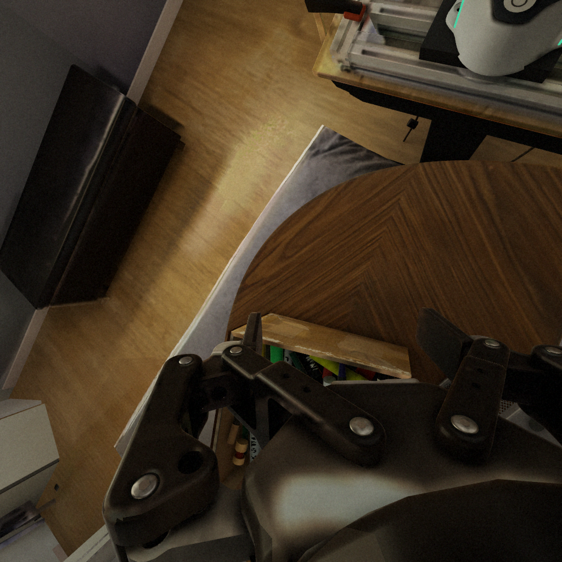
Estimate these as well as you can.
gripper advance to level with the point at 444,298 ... 6.4 inches
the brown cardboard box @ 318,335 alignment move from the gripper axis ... 0.5 inches right and 3.8 inches down
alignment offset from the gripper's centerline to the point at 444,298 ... 6.6 inches right and 2.1 inches down
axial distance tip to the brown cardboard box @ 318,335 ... 5.8 inches
